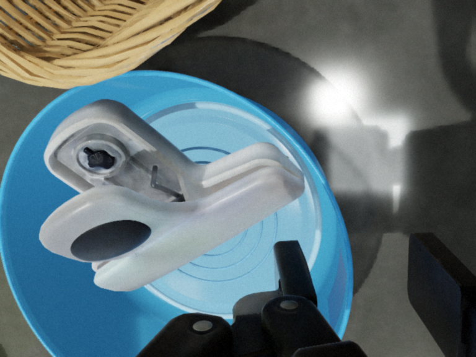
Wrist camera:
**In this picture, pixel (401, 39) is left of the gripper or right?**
Right

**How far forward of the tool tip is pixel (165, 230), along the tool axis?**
0.5 inches

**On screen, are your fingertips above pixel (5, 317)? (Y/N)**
Y

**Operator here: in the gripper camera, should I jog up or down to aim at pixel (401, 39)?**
Up

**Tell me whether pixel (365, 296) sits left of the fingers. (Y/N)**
N

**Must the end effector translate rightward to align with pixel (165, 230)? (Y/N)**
N

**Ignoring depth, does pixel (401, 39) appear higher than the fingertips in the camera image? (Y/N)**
Y

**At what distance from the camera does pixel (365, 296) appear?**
8.3 inches

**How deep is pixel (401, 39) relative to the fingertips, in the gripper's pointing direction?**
1.3 inches

